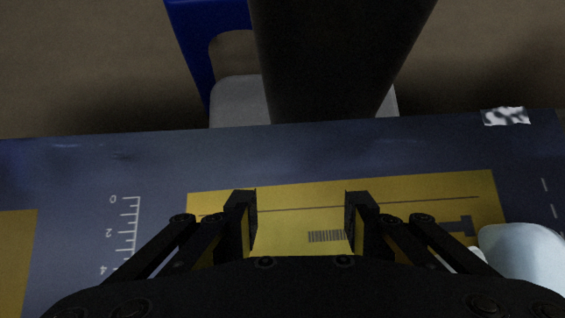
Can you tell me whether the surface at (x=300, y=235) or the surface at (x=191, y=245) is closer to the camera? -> The surface at (x=191, y=245)
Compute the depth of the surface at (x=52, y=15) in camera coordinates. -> 1.215 m
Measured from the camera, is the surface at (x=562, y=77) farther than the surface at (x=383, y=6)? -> Yes
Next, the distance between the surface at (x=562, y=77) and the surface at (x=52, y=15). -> 1.954 m
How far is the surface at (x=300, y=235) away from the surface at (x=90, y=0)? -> 1.489 m
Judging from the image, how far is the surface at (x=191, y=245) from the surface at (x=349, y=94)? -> 0.176 m
